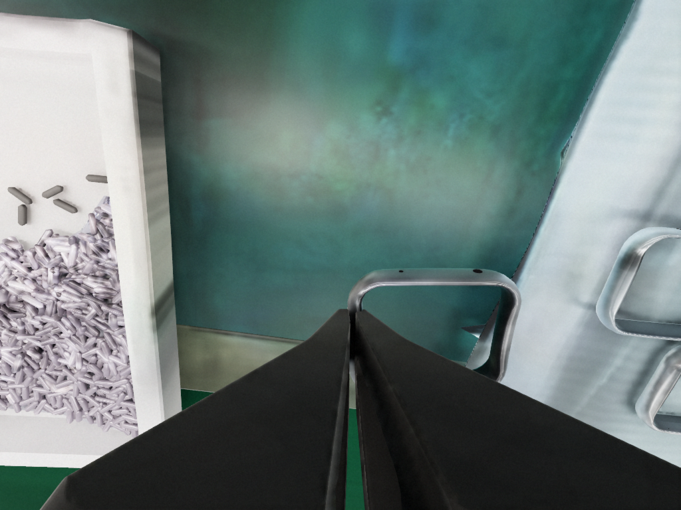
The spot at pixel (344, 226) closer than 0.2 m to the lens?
yep
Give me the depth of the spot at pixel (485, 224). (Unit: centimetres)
I'd say 15.1 cm.
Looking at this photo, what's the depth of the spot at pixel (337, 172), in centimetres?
Roughly 14.2 cm from the viewpoint.
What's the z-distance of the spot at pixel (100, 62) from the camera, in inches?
About 4.1 in.
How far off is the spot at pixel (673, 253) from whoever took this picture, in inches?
The camera is 4.8 in from the spot at pixel (673, 253).
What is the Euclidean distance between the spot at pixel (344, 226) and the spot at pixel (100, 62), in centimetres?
Straight line: 9.9 cm.
